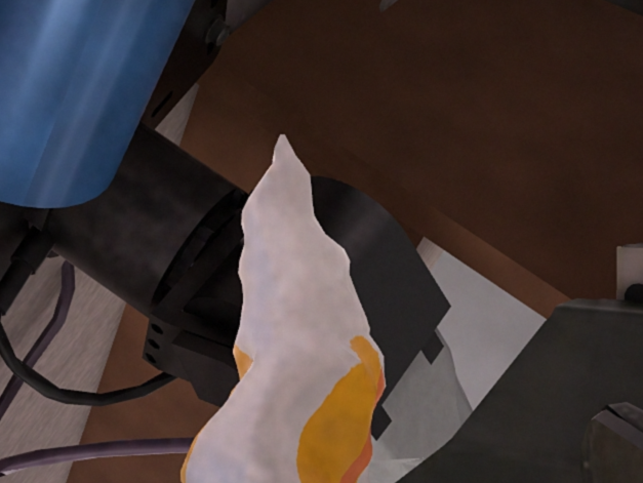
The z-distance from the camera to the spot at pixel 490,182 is 57 cm.
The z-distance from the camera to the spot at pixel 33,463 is 44 cm.
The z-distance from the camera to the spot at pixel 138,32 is 29 cm.
